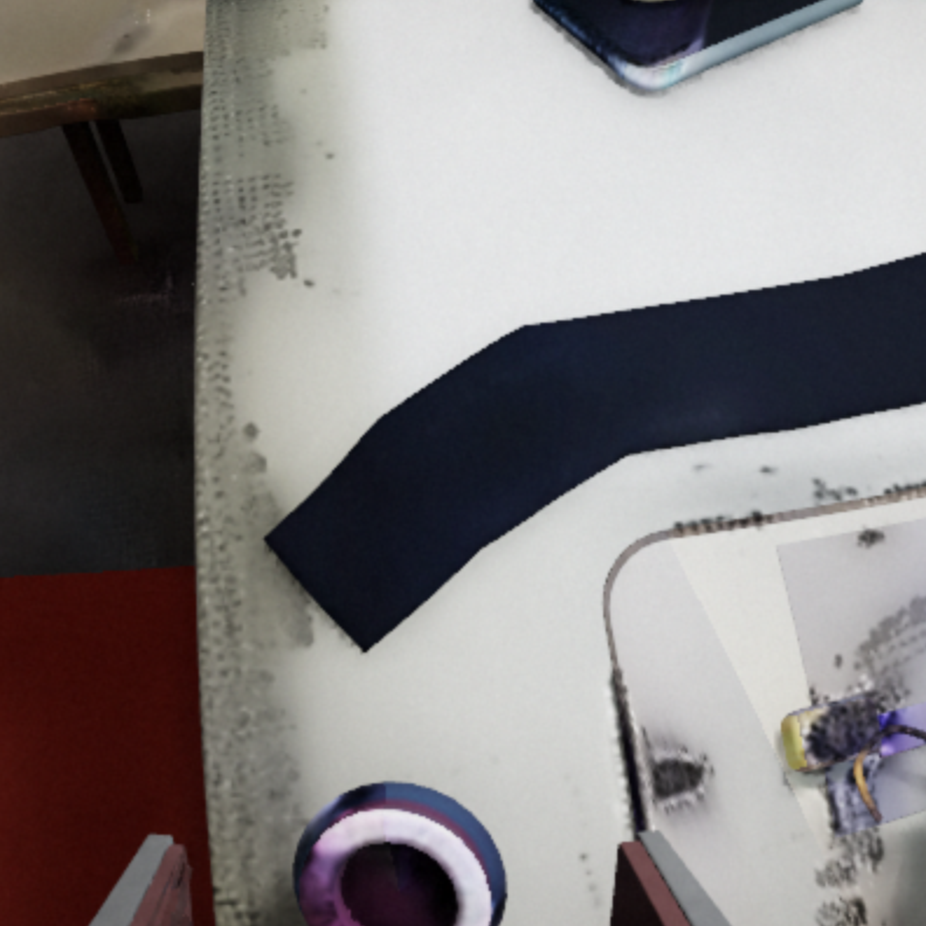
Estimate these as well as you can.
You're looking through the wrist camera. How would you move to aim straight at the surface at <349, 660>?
1.2 centimeters to the left, 0.7 centimeters up.
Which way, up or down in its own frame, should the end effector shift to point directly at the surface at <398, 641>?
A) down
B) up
B) up
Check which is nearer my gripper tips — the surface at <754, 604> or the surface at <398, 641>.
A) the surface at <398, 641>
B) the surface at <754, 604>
A) the surface at <398, 641>
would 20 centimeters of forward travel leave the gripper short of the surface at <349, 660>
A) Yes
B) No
B) No
